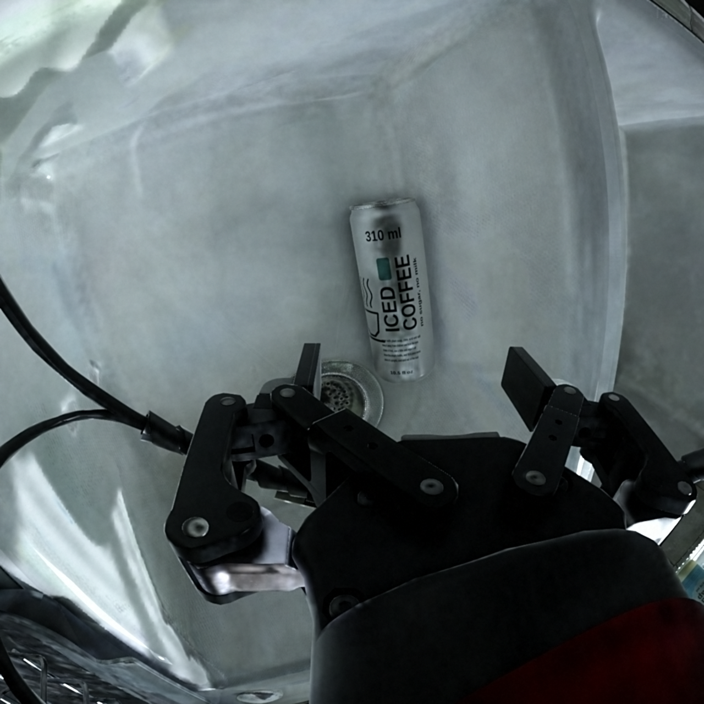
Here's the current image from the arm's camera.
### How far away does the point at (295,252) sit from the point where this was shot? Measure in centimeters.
About 30.1 cm

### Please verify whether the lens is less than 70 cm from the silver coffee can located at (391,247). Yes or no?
Yes

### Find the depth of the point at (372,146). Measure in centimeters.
About 28.2 cm

